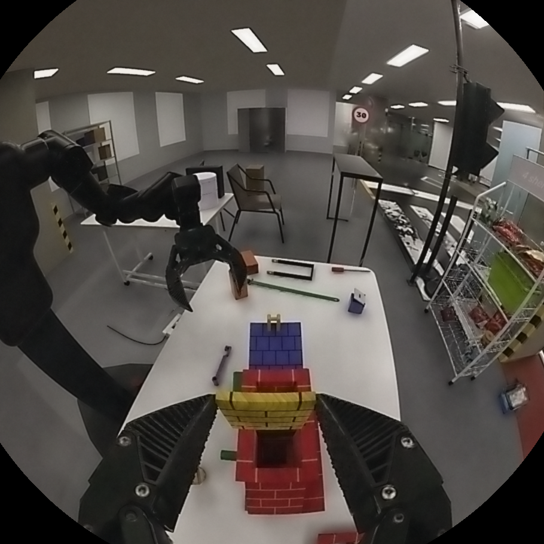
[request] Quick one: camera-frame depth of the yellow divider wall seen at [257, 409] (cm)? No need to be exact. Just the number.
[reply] 11
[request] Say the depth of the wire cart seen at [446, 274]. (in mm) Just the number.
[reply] 1325
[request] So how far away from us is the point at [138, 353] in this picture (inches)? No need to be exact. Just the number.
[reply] 51
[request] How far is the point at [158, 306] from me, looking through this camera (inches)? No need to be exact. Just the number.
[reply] 65
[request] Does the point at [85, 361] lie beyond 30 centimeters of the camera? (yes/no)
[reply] yes
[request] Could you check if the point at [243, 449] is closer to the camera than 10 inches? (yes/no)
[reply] yes
